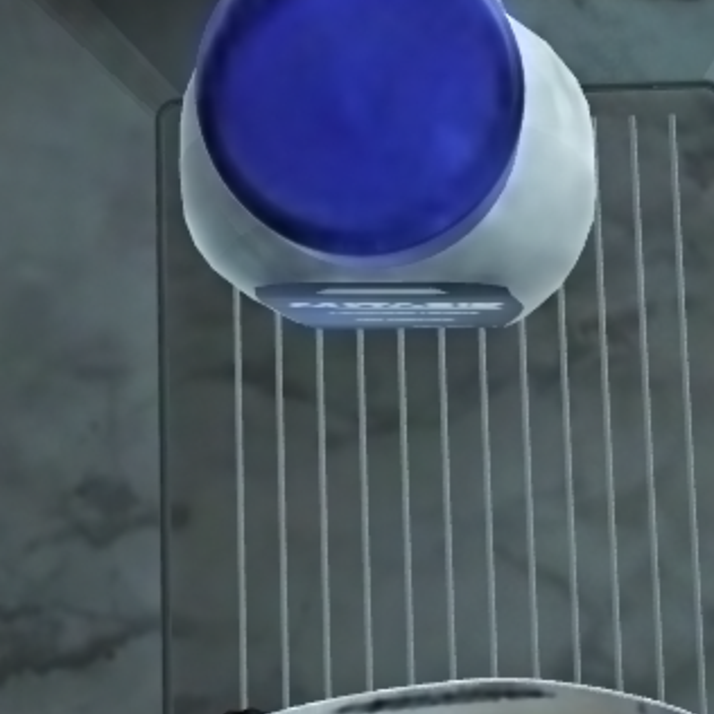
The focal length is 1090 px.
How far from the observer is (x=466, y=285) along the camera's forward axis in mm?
153

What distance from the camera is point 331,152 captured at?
0.128 meters

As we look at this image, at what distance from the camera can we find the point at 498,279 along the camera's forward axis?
0.155 meters

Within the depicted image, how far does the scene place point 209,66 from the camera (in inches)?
5.19

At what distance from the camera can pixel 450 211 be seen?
12.5 cm

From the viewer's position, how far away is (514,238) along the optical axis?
0.491ft

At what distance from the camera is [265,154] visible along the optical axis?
0.129m

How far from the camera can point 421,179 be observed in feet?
0.412

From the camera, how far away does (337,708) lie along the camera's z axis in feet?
0.392
